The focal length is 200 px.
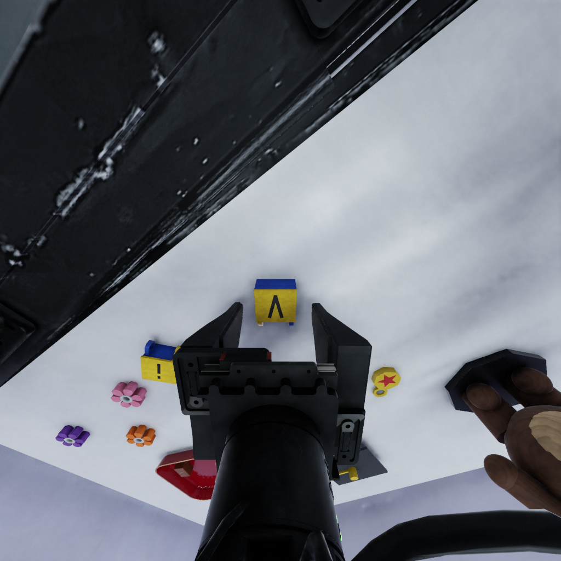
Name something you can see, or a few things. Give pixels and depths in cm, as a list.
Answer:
- orange flower bead (135, 433): 33.3 cm
- purple flower bead (69, 439): 34.5 cm
- medal (388, 382): 28.3 cm
- pink flower bead (130, 393): 28.7 cm

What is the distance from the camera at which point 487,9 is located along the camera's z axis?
0.132m

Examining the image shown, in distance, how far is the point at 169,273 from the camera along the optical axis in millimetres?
217

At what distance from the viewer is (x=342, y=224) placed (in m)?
0.194

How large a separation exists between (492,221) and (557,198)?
0.181ft

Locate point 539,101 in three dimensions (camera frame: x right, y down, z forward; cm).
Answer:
(20.2, -13.9, 15.3)

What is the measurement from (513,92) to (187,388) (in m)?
0.322

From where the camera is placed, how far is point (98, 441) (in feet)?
1.216

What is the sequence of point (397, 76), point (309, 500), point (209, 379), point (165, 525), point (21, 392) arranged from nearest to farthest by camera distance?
point (309, 500)
point (209, 379)
point (397, 76)
point (21, 392)
point (165, 525)

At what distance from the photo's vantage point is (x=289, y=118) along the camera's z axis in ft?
0.523

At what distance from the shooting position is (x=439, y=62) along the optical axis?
0.471ft

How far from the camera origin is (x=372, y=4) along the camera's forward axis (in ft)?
0.435

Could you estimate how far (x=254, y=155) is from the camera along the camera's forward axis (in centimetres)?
17.1

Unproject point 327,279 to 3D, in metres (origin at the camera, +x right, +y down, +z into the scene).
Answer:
(0.053, -0.001, 0.221)

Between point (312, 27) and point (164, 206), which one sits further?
point (164, 206)

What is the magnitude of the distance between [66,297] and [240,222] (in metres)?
0.231

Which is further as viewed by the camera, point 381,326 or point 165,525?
point 165,525

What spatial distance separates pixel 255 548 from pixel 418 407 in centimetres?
36.8
